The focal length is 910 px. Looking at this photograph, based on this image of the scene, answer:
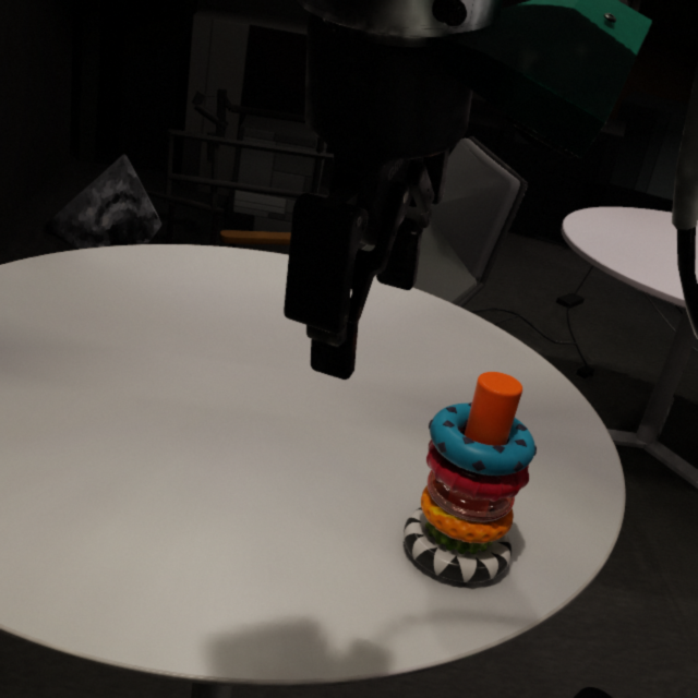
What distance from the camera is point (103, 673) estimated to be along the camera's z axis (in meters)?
2.018

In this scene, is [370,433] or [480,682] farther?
[480,682]

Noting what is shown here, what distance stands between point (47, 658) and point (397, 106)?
1.960m

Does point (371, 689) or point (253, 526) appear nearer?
point (253, 526)

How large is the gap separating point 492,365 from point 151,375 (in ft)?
1.542

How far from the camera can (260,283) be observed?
1.385 metres

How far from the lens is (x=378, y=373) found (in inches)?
46.73

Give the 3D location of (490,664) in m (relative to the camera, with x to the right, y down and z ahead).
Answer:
(0.349, 0.779, 2.240)

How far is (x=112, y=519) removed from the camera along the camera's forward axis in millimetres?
845

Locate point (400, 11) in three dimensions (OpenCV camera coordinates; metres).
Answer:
(0.020, -0.129, 0.346)

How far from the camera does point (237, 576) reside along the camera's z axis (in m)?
0.804

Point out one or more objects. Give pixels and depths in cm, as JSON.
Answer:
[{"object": "blue ring", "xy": [471, 452], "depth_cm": 78.4}, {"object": "yellow-orange ring", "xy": [435, 518], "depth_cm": 83.1}, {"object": "ring stacking stand", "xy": [421, 541], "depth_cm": 85.1}]

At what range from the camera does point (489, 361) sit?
1272 mm

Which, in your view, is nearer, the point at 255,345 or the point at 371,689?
the point at 255,345

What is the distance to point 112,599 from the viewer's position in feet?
2.479

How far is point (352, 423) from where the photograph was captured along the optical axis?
1.065m

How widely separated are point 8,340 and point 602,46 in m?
0.905

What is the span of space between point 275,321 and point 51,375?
33.6 centimetres
